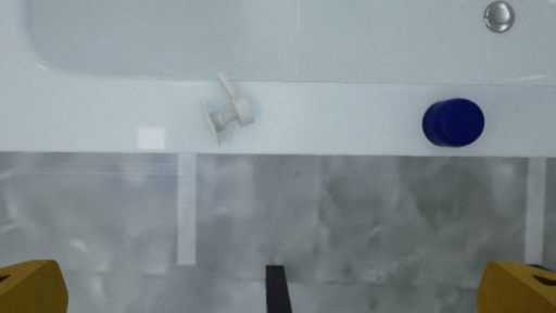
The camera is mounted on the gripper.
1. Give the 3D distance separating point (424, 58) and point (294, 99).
59 centimeters
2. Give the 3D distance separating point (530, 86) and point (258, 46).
48 centimeters
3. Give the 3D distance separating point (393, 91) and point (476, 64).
60 centimeters
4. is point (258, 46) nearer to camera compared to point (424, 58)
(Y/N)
Y
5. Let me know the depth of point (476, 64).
87 centimeters
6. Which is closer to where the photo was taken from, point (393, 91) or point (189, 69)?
Point (393, 91)
